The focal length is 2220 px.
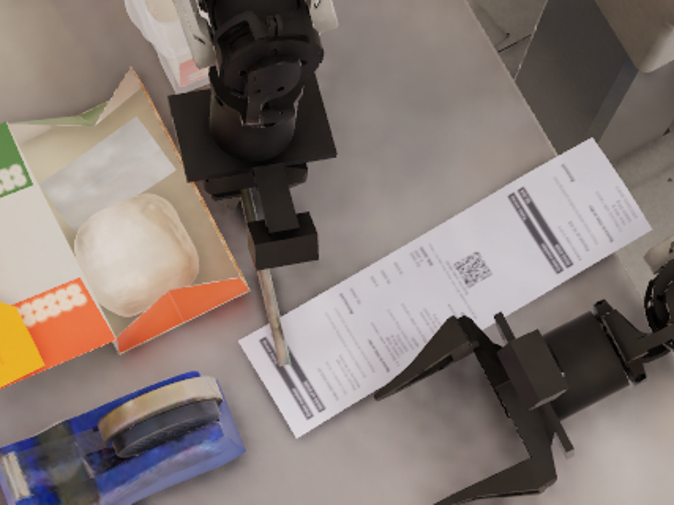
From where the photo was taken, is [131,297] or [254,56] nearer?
[254,56]

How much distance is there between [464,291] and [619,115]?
0.503 metres

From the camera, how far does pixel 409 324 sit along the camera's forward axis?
5.143 ft

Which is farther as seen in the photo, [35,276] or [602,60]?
[602,60]

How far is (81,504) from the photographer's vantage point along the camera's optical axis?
4.831 ft

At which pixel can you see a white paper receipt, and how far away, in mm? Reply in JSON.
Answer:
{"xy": [398, 306], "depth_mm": 1571}

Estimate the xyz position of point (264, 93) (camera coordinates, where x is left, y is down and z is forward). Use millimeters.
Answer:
(45, -98, 1378)

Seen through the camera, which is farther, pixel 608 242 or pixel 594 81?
pixel 594 81

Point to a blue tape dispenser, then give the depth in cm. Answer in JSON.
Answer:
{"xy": [86, 456], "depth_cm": 151.1}

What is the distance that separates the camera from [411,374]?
1476 mm

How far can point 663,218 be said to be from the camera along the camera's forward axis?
221.4 centimetres

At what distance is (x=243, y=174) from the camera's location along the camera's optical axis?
4.863 ft

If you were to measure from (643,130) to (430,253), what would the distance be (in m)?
0.627

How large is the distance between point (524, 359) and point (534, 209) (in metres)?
0.227

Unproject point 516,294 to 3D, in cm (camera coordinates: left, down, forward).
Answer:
(-12.8, 3.0, 157.8)

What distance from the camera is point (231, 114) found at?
1429 mm

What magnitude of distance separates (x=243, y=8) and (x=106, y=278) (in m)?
0.257

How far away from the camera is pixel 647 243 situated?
220.7cm

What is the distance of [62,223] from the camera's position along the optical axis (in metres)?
1.574
